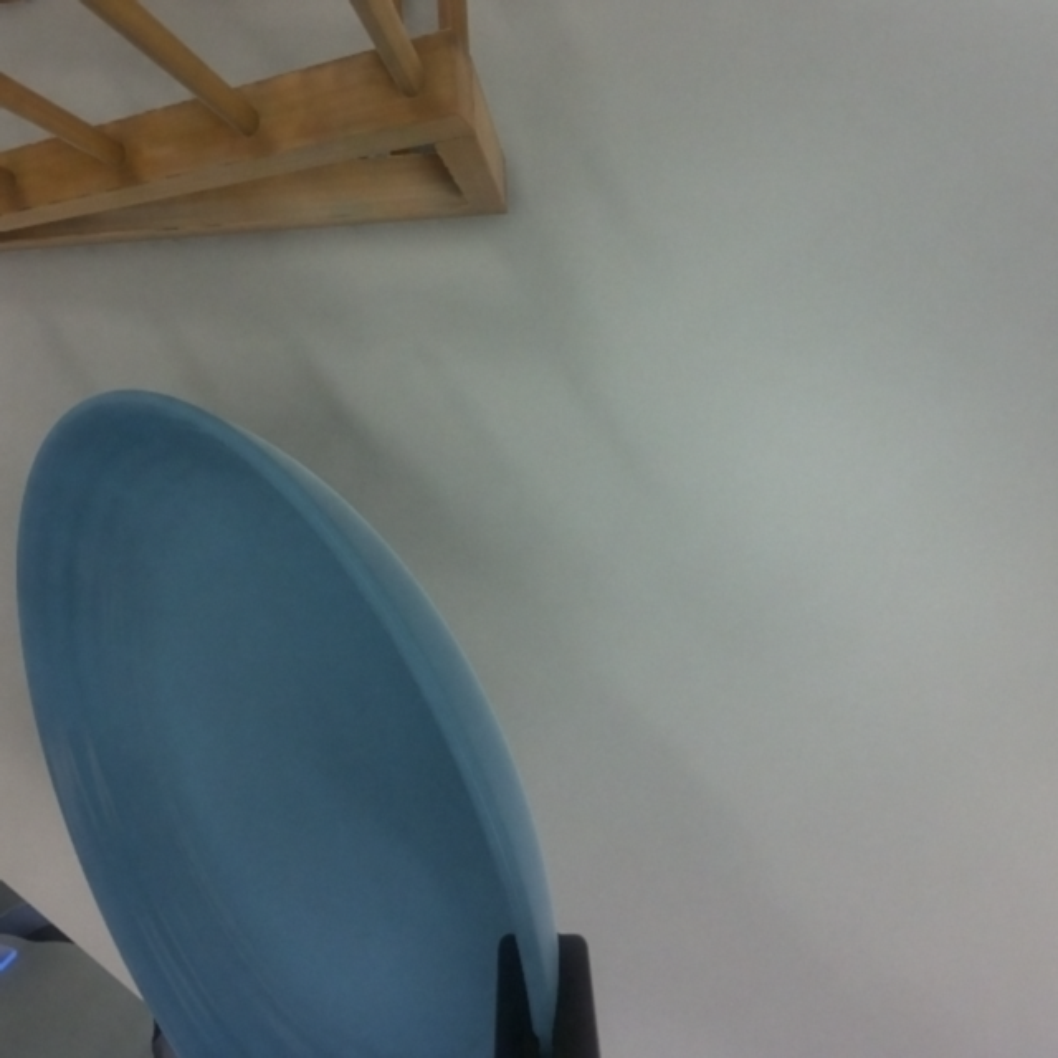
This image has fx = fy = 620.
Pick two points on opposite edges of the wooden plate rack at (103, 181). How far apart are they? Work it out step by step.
True size ≈ 13.4 cm
Opposite edges: (36, 126), (484, 93)
Apparent size = √((484 − 36)² + (126 − 93)²) = 449 px
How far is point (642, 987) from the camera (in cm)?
35.6
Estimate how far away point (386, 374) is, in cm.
29.2
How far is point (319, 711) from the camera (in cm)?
14.5
